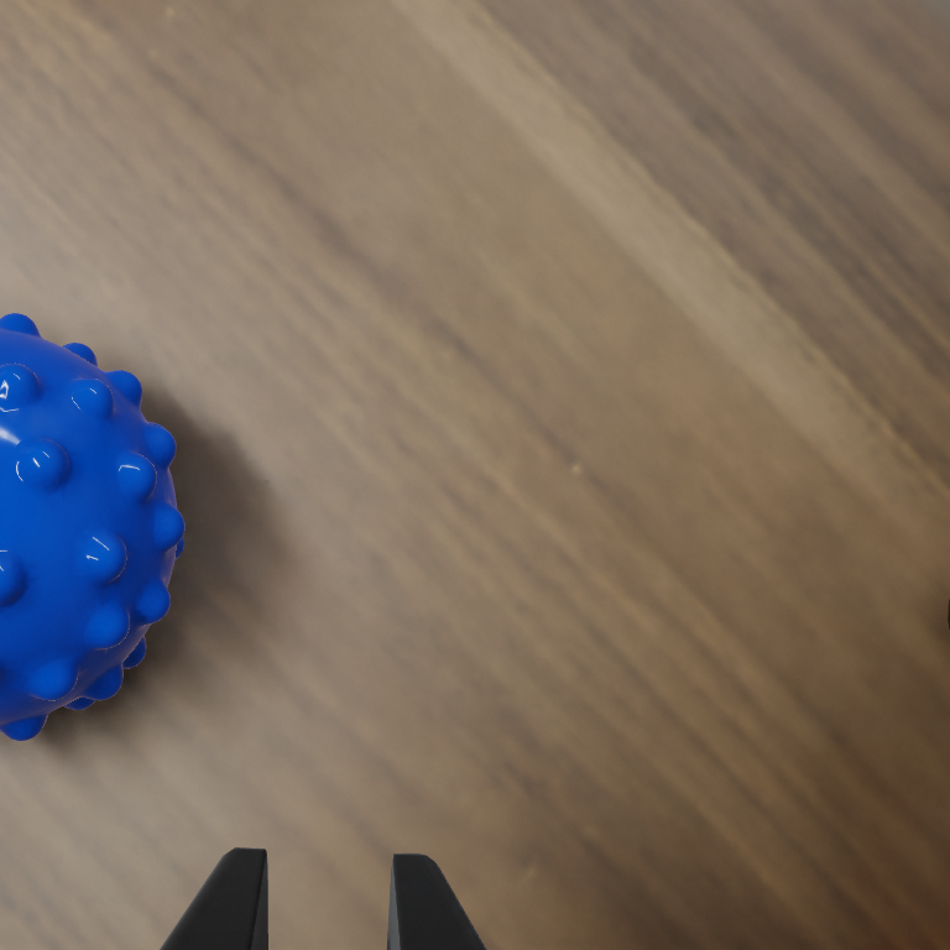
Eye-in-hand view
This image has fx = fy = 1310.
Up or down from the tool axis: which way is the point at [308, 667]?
In the gripper's frame, the vertical direction toward the point at [308, 667] is down.

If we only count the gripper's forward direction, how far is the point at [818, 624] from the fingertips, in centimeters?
Approximately 11.3 cm.

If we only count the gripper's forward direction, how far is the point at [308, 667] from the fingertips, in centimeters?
Approximately 10.4 cm.

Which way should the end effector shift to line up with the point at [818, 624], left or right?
Going by the photo, right.

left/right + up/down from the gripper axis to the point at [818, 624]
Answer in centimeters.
Go 8.2 cm to the right and 4.6 cm down.

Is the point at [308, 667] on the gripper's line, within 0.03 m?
No.

